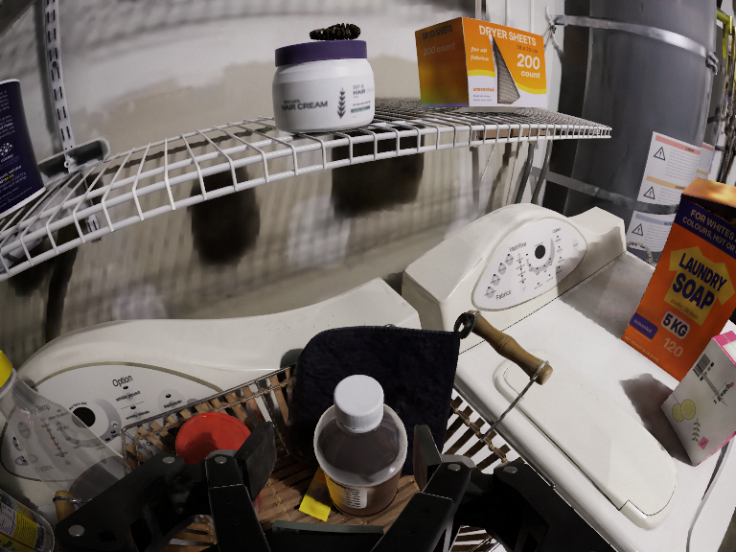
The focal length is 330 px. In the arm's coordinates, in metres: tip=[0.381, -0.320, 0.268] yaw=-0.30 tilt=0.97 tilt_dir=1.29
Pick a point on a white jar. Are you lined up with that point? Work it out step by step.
White jar: at (301, 104)
Where the gripper would land if it went straight down: (359, 528)
Error right in the picture ≈ -0.046 m
Error up in the picture ≈ 0.227 m
Picture right, in the arm's axes = (cos(yaw), sin(yaw)) = (cos(-0.30), sin(-0.30)) = (0.955, -0.296)
Picture up, in the arm's axes = (-sin(yaw), cos(yaw)) = (0.296, 0.955)
Move = error right × picture right + error up × picture up = -0.046 × (0.955, -0.296) + 0.227 × (0.296, 0.955) = (0.023, 0.230) m
Goal = tip + move = (0.381, -0.320) + (0.023, 0.230) = (0.404, -0.090) m
Distance to move = √(0.023² + 0.230²) = 0.231 m
Lined up (within 0.02 m)? 0.231 ≥ 0.02, so no
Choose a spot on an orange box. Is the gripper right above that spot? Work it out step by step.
Orange box: at (475, 69)
Where the gripper would land if it went straight down: (359, 528)
Error right in the picture ≈ 0.148 m
Error up in the picture ≈ 0.361 m
Picture right, in the arm's axes = (cos(yaw), sin(yaw)) = (cos(-0.30), sin(-0.30)) = (0.955, -0.296)
Picture up, in the arm's axes = (-sin(yaw), cos(yaw)) = (0.296, 0.955)
Move = error right × picture right + error up × picture up = 0.148 × (0.955, -0.296) + 0.361 × (0.296, 0.955) = (0.248, 0.301) m
Goal = tip + move = (0.381, -0.320) + (0.248, 0.301) = (0.629, -0.019) m
Distance to move = √(0.248² + 0.301²) = 0.390 m
Lined up (within 0.02 m)? 0.390 ≥ 0.02, so no
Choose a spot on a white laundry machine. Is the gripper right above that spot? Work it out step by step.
White laundry machine: at (628, 467)
Where the gripper would land if it went straight down: (359, 528)
Error right in the picture ≈ 0.326 m
Error up in the picture ≈ 0.016 m
Picture right, in the arm's axes = (cos(yaw), sin(yaw)) = (cos(-0.30), sin(-0.30)) = (0.955, -0.296)
Picture up, in the arm's axes = (-sin(yaw), cos(yaw)) = (0.296, 0.955)
Move = error right × picture right + error up × picture up = 0.326 × (0.955, -0.296) + 0.016 × (0.296, 0.955) = (0.316, -0.081) m
Goal = tip + move = (0.381, -0.320) + (0.316, -0.081) = (0.697, -0.401) m
Distance to move = √(0.316² + (-0.081)²) = 0.326 m
Lined up (within 0.02 m)? 0.326 ≥ 0.02, so no
